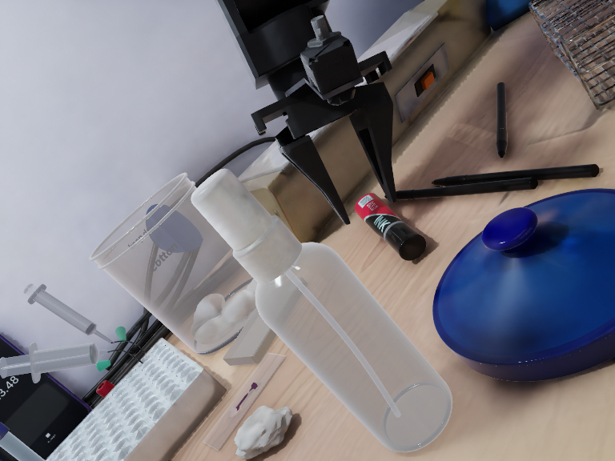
(1) Is the distance from the camera to the steel wire rack located at (604, 21) smaller than the distance from the camera to the clear spray bottle located at (302, 310)? (Y/N)
Solution: N.
(2) Is point (553, 387) farther from the camera than the white tube tray located at (155, 408)? (Y/N)
Solution: N.
(3) Point (322, 431) vs point (484, 162): is the first one farther from the camera? (Y/N)
Solution: N.
(4) How far is the steel wire rack located at (604, 21) to the clear spray bottle located at (302, 310)? Roughly is fine. Use a full sentence.
Solution: The real-world distance between the steel wire rack located at (604, 21) and the clear spray bottle located at (302, 310) is approximately 0.26 metres.
(5) Compare the depth of point (500, 194) and point (410, 122). Which is farther? Use a full sentence.
Solution: Of point (500, 194) and point (410, 122), the more remote from the camera is point (410, 122).
(6) What depth would a depth sensor at the camera report for point (428, 138)? Roughly is fine. Use a full sentence.
Solution: From the lens, point (428, 138) is about 0.51 metres away.
(7) Is point (52, 49) out past 1 metre from the camera? (Y/N)
Solution: N.
